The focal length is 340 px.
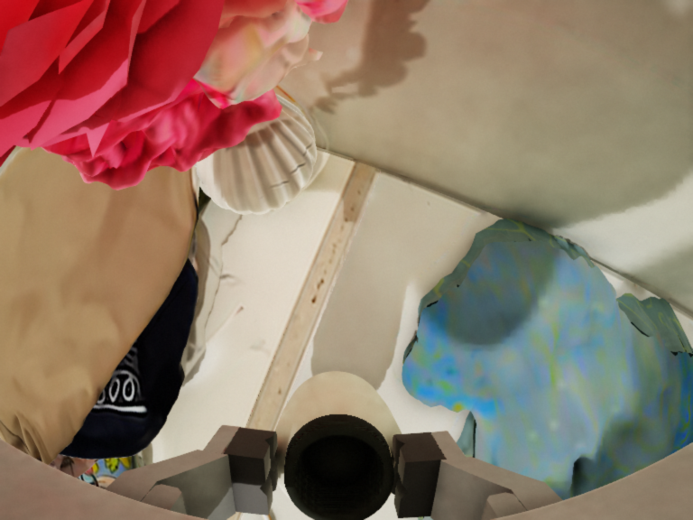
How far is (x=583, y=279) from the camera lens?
20.0cm

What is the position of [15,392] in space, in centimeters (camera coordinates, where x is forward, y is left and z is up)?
(10.4, 17.2, -6.9)

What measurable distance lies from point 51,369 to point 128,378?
0.044 meters

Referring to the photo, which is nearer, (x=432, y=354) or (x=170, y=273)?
(x=170, y=273)

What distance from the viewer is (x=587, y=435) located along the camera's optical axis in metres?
0.163

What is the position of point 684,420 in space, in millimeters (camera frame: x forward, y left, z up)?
(147, -267, -127)

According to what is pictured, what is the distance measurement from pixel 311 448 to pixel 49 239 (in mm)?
181

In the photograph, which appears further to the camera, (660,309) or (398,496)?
(660,309)

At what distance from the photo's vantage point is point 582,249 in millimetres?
234

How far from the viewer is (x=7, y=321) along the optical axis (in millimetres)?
117

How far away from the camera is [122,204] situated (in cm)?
16.8

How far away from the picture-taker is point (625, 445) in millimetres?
158

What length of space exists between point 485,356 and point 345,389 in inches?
5.34

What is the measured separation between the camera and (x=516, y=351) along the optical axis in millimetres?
199

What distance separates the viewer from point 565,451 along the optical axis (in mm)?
161

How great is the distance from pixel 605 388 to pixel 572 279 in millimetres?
83
